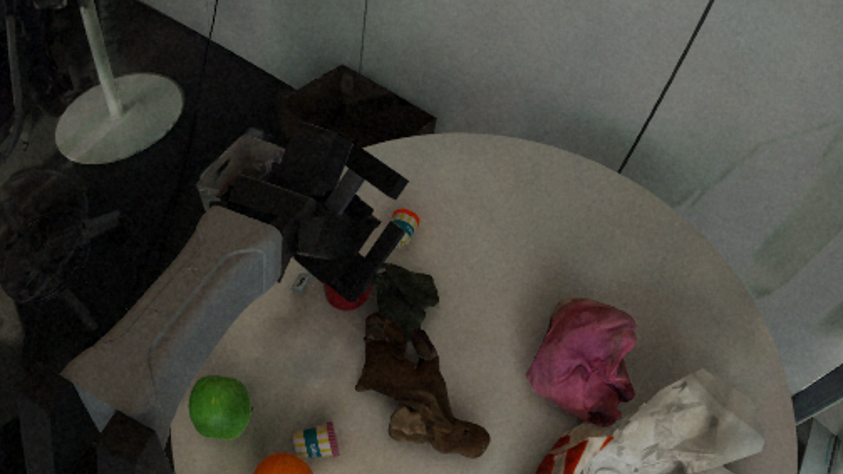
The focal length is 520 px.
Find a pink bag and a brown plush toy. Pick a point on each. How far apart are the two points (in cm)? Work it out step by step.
Pink bag: pixel (595, 382), depth ≈ 66.6 cm
Brown plush toy: pixel (433, 406), depth ≈ 60.7 cm
Offset across the image ≈ 22.0 cm
Depth offset = 66.6 − 60.7 = 5.9 cm
Total distance = √(offset across the image² + depth offset²) = √(22.0² + 5.9²) = 22.8 cm
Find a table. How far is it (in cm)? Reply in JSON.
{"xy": [134, 124], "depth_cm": 186.3}
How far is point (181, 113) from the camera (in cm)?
197.1
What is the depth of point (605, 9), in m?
1.169
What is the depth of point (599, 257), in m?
0.864
